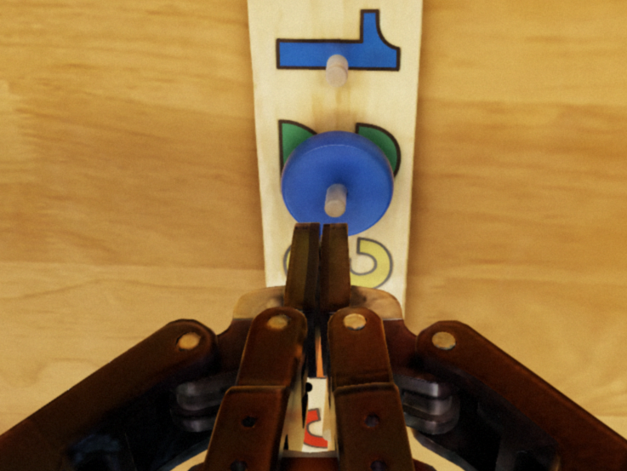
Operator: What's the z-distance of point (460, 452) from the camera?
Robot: roughly 139 millimeters
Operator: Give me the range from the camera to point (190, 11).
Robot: roughly 209 millimeters
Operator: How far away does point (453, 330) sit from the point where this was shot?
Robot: roughly 137 millimeters
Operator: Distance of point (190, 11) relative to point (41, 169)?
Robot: roughly 85 millimeters
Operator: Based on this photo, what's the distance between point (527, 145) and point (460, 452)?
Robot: roughly 128 millimeters
